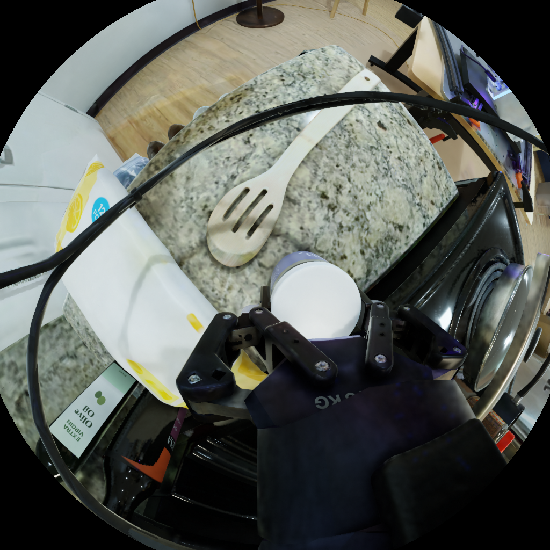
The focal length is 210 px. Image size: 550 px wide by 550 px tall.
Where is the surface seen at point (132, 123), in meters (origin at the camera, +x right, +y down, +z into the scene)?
(-0.905, -0.963, 0.840)

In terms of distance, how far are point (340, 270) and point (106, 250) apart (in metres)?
0.205

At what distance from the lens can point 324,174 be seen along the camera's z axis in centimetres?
19.3

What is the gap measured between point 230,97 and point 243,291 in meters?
0.224

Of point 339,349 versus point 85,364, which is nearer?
point 339,349

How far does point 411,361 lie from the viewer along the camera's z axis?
3.02 inches

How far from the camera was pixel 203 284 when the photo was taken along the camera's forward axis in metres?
0.214

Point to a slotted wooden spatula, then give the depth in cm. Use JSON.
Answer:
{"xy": [237, 247], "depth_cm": 19.5}

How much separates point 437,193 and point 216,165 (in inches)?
10.84

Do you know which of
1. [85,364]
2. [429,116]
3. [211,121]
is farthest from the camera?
[429,116]

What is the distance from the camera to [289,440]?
4.0cm

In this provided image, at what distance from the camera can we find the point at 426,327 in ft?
0.306

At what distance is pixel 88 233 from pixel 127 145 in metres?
1.397

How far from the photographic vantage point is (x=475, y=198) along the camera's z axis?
160mm

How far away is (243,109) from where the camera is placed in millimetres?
173

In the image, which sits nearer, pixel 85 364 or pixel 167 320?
pixel 167 320

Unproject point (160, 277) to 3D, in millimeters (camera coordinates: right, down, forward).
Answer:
(-99, 3, 160)

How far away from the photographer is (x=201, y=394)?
0.215 ft
